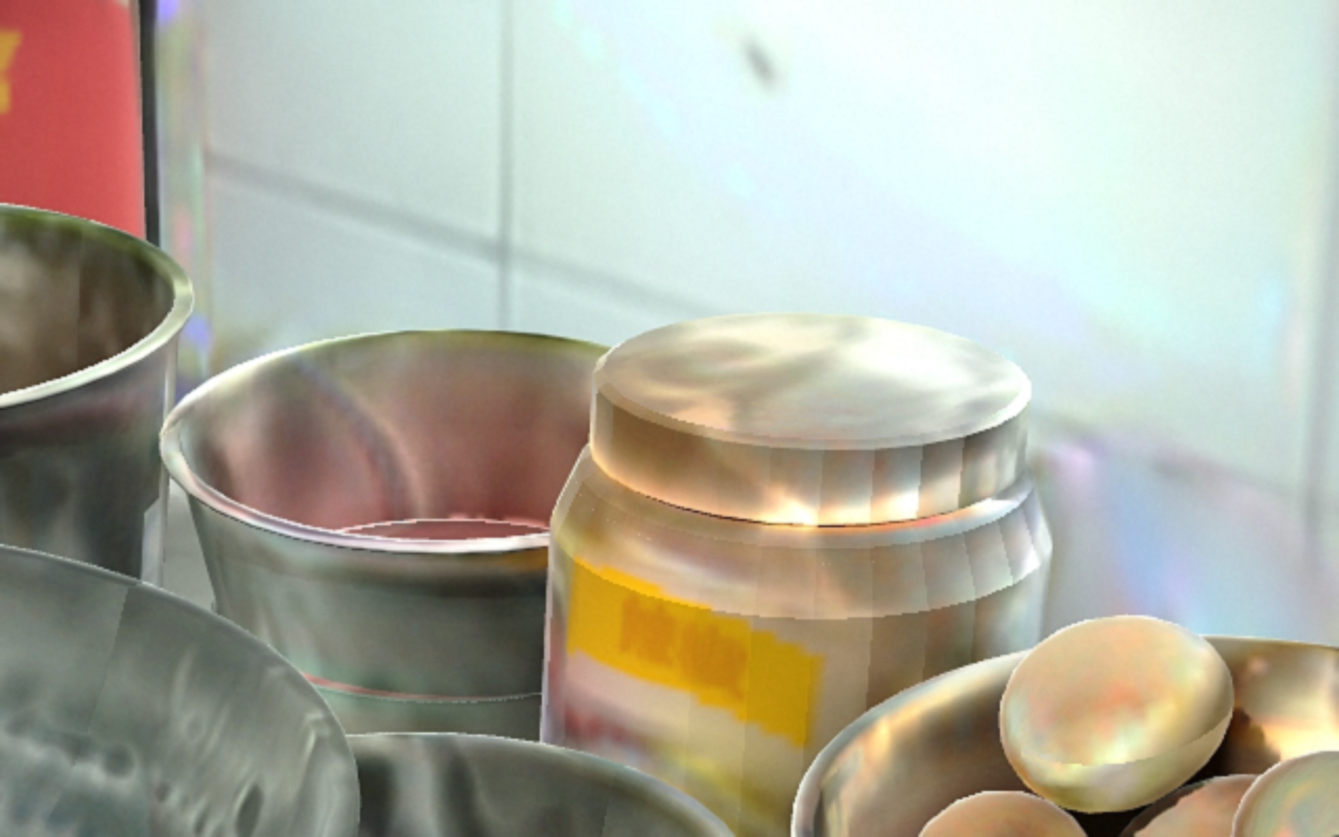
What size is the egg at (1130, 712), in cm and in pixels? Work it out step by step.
Real span: about 5.1 cm
Endpoints: (1000, 721), (1232, 705)
Apparent span = sqrt((1232 - 1000)^2 + (721 - 705)^2) = 233 px
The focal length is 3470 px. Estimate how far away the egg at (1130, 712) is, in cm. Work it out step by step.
Depth = focal length * real span / apparent span = 3470 * 5.1 / 233 = 76.0 cm
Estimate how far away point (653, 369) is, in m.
0.803
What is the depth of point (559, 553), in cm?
79.7
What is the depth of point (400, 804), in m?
0.789
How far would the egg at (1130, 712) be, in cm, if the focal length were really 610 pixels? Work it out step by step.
Depth = focal length * real span / apparent span = 610 * 5.1 / 233 = 13.4 cm
